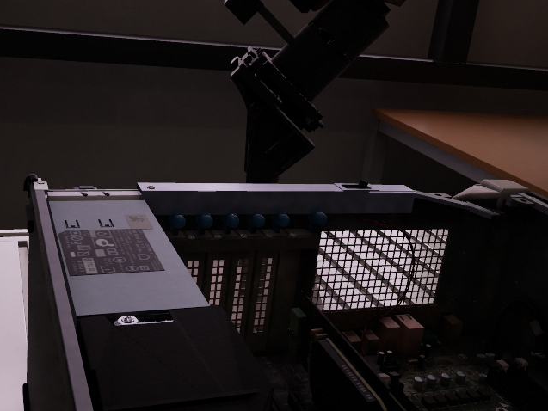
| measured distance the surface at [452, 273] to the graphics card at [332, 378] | 21.5 centimeters |
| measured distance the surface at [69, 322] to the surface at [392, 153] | 218.5 centimeters |
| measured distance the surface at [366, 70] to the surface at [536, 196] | 161.0 centimeters |
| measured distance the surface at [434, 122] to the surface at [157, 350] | 193.5 centimeters |
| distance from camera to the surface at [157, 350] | 30.1 centimeters |
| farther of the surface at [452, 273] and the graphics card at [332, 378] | the surface at [452, 273] |
